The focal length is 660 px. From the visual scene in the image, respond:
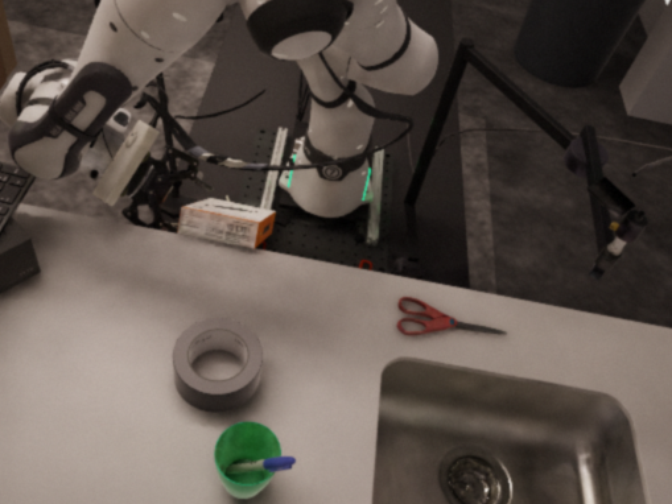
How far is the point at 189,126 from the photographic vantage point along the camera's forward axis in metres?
2.520

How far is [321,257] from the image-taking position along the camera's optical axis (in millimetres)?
1223

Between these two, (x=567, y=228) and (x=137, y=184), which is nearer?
(x=137, y=184)

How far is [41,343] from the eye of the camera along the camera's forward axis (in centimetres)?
88.9

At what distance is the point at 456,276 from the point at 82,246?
2.216 feet

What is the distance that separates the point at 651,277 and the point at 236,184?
68.93 inches

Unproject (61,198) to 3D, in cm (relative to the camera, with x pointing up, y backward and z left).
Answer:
(17.8, -218.4, 91.3)

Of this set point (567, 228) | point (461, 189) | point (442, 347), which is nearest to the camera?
point (442, 347)

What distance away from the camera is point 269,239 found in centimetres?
123.1

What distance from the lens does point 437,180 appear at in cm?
144.3

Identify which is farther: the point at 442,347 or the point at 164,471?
the point at 442,347

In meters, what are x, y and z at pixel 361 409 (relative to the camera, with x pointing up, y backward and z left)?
(-0.218, -0.906, -0.035)

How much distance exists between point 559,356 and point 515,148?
1896mm

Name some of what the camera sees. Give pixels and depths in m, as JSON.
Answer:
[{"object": "pen", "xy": [235, 469], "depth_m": 0.794}, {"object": "sink strainer", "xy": [474, 479], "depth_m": 1.062}, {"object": "red scissors", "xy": [441, 323], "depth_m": 1.012}]

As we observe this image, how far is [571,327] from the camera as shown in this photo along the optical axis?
1062 millimetres

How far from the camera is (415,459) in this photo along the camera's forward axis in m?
1.035

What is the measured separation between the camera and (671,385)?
1.020m

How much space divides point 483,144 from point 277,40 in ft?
7.149
